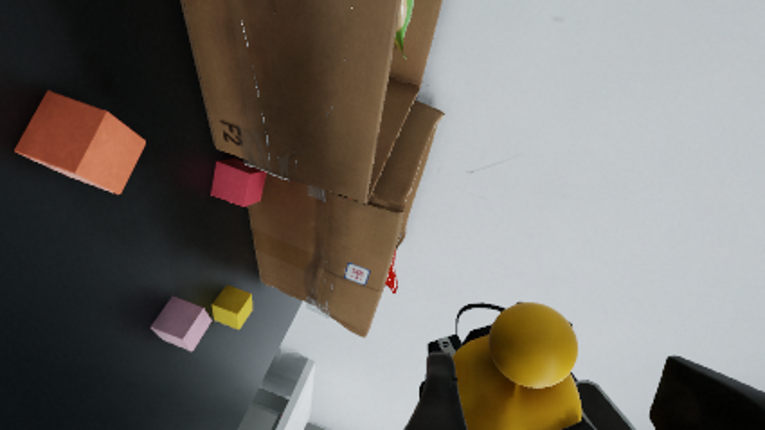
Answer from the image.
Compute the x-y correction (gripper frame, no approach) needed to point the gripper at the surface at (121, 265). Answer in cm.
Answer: left: 25.1 cm; down: 3.4 cm
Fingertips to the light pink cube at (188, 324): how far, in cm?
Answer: 34.6 cm
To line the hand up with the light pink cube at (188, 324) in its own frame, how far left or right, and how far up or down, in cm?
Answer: left: 23.6 cm; down: 11.1 cm
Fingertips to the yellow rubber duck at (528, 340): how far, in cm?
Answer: 1.5 cm
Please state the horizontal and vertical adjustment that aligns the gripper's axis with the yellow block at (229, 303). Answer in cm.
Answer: left: 24.4 cm; down: 14.0 cm
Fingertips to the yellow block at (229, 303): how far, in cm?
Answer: 43.8 cm
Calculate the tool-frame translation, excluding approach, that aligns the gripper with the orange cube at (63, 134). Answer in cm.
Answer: left: 20.8 cm; up: 6.5 cm
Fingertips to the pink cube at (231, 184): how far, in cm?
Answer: 34.2 cm
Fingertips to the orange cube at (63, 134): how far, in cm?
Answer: 23.9 cm
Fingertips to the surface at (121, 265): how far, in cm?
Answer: 30.8 cm
